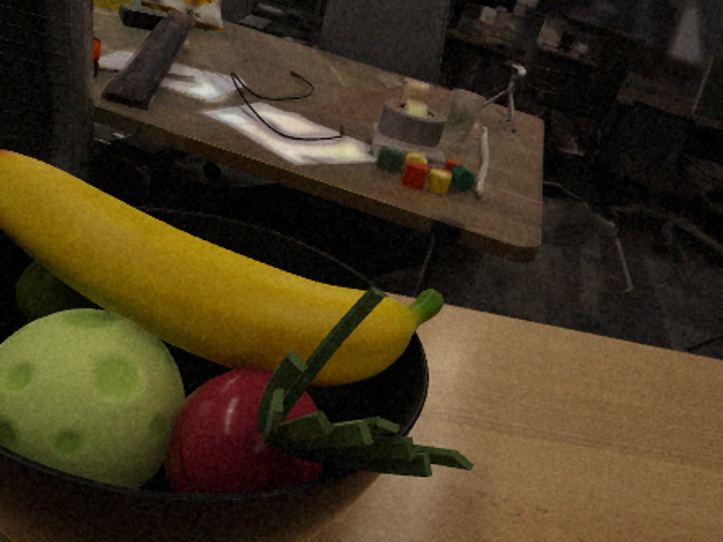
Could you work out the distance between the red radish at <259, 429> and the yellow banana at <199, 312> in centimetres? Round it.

4 centimetres.

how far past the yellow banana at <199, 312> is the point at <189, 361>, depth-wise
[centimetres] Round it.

4 centimetres.

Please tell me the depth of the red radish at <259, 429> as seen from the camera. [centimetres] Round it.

20 centimetres.

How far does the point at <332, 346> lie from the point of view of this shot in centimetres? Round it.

18 centimetres.

